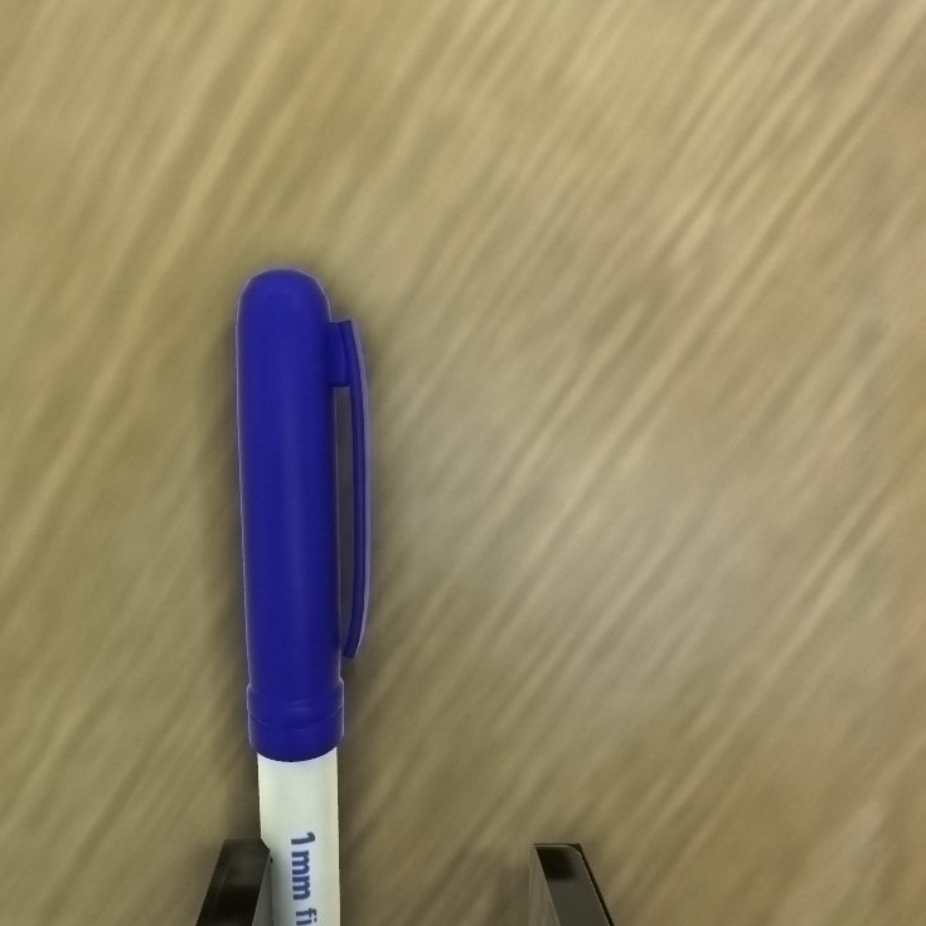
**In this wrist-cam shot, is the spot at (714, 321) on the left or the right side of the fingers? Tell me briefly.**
Right!

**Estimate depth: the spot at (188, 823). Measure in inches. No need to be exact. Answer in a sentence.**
It's 4 inches away.

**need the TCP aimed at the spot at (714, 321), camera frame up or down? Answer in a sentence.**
Shift up.

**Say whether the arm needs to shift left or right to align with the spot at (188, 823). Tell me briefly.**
Left!

